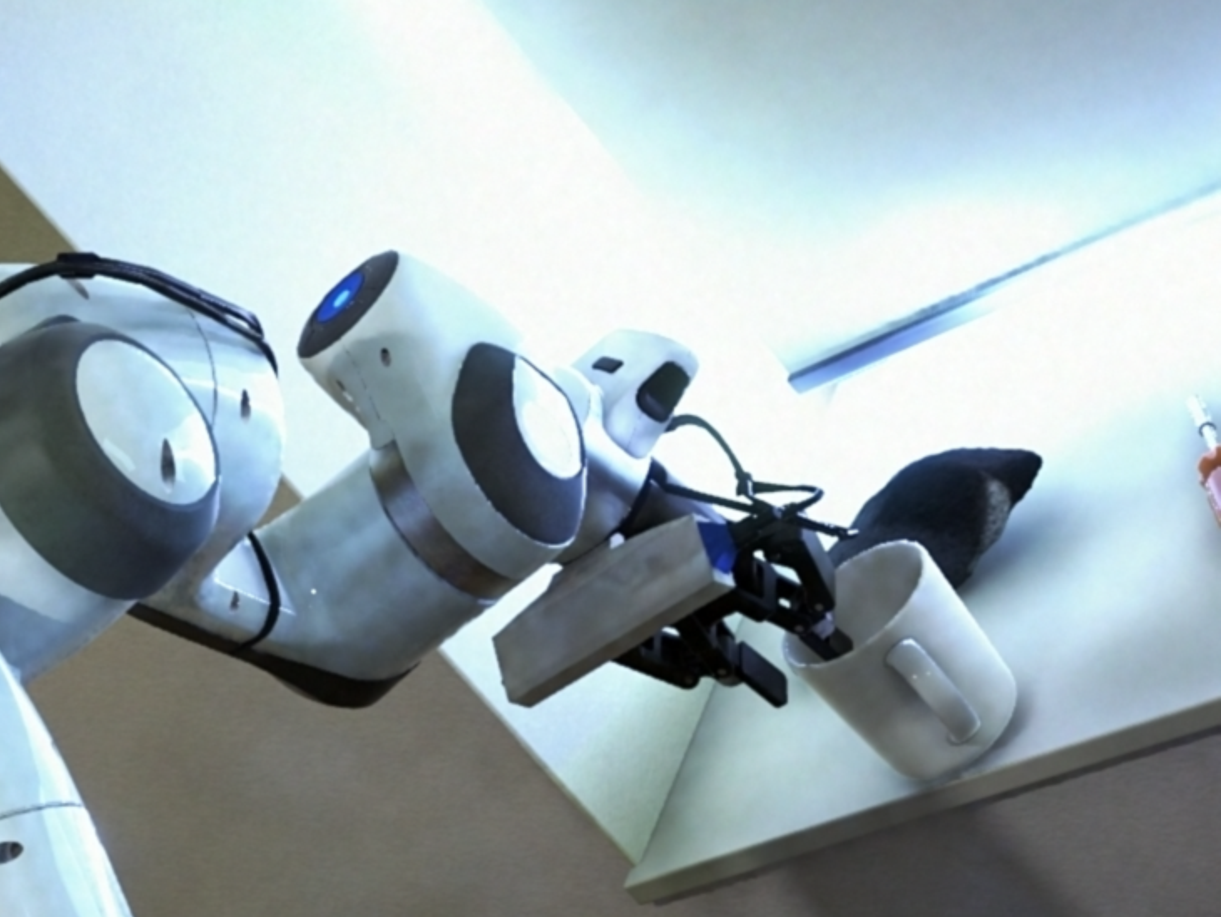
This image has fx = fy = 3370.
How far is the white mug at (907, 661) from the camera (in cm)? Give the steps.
Physical span ≈ 8.6 cm
Endpoints: (846, 723), (964, 605)
Span in the image = √((964 - 846)² + (723 - 605)²) = 167 px
Depth = focal length × physical span / span in the image = 3370 × 8.6 / 167 = 173.5 cm
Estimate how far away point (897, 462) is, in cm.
208.0
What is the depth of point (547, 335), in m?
2.018
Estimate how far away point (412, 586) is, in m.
1.556
